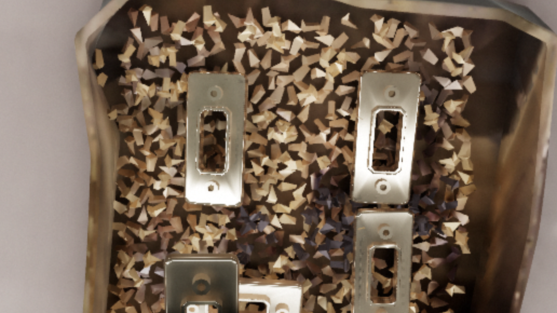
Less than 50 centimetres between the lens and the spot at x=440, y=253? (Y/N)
Y

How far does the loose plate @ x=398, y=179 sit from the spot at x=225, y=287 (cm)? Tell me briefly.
7.2 centimetres or so.

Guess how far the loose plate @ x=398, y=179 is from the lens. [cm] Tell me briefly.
Close to 22.4 centimetres.

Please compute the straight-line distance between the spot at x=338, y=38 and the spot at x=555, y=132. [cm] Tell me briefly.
Best guess: 7.2 centimetres.

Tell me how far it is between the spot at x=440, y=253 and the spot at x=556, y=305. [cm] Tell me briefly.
About 4.4 centimetres.

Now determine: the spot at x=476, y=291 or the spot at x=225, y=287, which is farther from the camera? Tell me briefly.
The spot at x=476, y=291.

